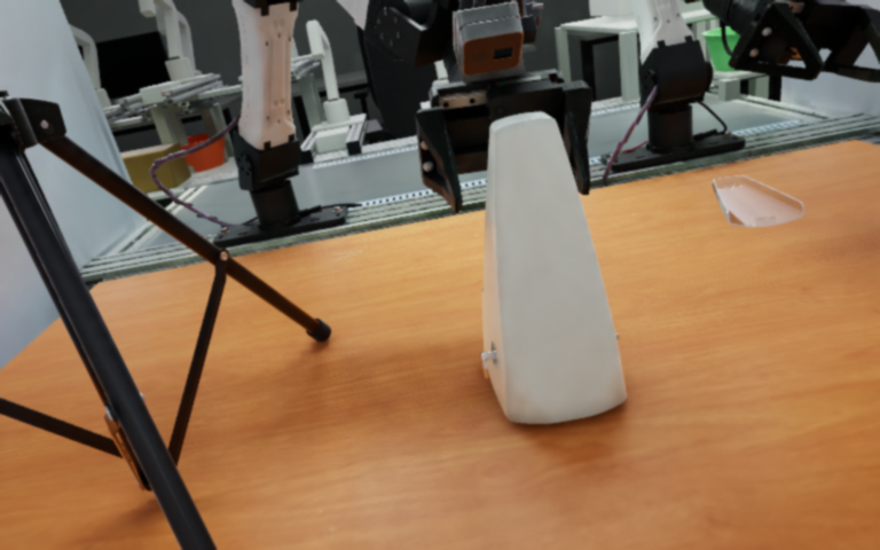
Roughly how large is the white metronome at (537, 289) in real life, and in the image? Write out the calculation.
Actual size ≈ 20.2 cm
Edges: (499, 119), (566, 420)
Size in the image = √((566 − 499)² + (420 − 119)²) = 308 px
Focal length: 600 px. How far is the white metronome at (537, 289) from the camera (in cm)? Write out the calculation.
Distance = focal length × actual size / size in the image = 600 × 20.2 / 308 = 39.4 cm
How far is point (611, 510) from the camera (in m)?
0.34
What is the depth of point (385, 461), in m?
0.41
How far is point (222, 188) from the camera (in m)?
1.32
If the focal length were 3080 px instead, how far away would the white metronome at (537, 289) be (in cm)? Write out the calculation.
Distance = focal length × actual size / size in the image = 3080 × 20.2 / 308 = 202.0 cm
